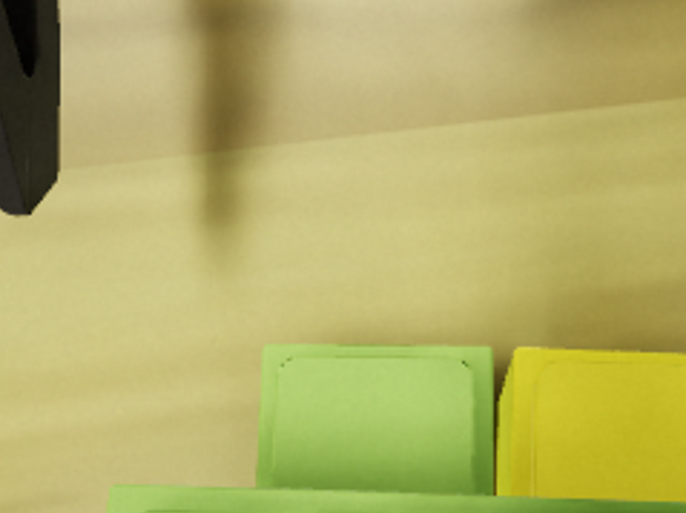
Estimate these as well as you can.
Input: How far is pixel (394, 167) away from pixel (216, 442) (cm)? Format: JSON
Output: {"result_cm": 5.7}
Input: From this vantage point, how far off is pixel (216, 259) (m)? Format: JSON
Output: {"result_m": 0.214}
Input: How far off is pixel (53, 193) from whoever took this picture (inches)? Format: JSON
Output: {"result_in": 8.6}
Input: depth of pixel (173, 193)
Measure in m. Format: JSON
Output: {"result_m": 0.218}
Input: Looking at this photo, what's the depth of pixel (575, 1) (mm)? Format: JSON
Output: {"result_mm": 224}
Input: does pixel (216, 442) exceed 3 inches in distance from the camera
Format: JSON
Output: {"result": true}
